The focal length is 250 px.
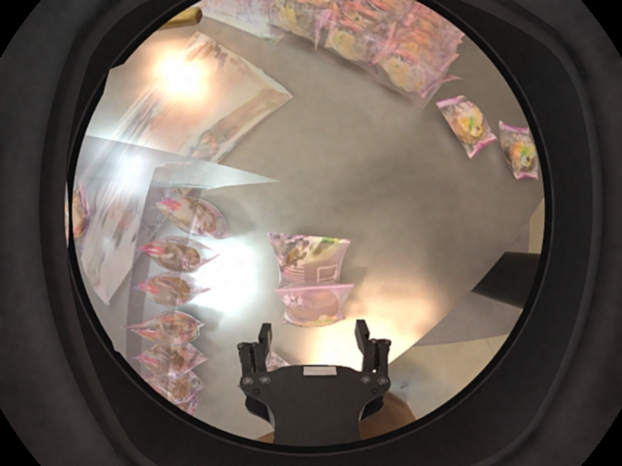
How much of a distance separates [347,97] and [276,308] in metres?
0.279

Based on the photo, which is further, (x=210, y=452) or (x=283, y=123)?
(x=283, y=123)

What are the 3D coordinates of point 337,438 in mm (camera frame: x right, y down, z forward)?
(13, 98, 89)

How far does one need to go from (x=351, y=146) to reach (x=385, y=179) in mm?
58

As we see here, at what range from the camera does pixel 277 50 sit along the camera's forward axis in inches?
11.24

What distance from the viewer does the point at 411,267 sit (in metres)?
0.280

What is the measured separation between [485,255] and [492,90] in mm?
281

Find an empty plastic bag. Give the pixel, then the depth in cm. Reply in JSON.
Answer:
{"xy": [198, 81], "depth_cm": 26.8}

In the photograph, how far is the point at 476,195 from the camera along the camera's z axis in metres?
0.282

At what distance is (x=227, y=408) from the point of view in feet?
0.902

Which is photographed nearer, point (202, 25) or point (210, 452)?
point (210, 452)

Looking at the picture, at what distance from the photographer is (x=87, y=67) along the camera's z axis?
0.009 meters

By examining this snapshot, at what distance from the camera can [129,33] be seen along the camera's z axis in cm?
0.9

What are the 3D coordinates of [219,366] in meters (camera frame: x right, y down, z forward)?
(-0.120, 0.177, 0.276)

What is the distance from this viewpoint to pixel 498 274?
444mm

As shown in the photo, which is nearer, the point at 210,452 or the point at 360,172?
the point at 210,452

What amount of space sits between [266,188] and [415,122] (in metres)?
0.213

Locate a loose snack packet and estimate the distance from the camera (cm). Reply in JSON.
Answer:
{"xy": [458, 107], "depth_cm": 25.7}

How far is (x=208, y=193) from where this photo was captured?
28.1 centimetres
